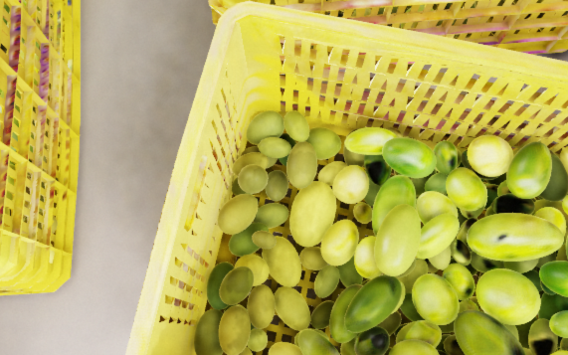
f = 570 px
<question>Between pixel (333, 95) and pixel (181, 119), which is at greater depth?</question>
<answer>Pixel (181, 119).</answer>
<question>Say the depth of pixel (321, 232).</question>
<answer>Roughly 66.9 cm.</answer>
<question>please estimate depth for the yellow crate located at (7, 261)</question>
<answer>Roughly 55.5 cm.</answer>
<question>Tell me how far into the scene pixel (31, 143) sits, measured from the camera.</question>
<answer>Roughly 61.6 cm.</answer>
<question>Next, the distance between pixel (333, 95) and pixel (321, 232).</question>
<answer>Roughly 15.8 cm.</answer>
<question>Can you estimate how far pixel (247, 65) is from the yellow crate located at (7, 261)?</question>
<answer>Roughly 31.0 cm.</answer>
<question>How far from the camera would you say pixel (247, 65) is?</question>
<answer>Roughly 60.1 cm.</answer>
